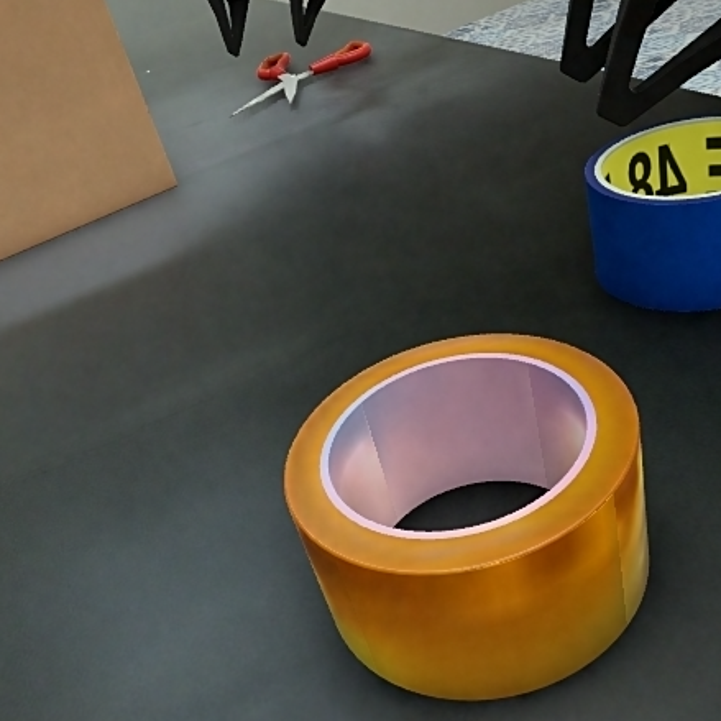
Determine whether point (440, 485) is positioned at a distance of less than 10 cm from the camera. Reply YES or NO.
NO
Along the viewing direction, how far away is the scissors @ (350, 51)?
about 81.7 cm
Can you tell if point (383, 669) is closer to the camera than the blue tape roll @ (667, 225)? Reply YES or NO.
YES
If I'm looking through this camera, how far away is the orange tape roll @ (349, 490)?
about 26.6 cm
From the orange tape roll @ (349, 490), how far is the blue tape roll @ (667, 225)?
about 17.2 cm
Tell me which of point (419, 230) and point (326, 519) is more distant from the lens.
point (419, 230)
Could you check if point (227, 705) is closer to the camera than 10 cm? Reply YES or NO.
NO
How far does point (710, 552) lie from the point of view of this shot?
about 25.4 cm
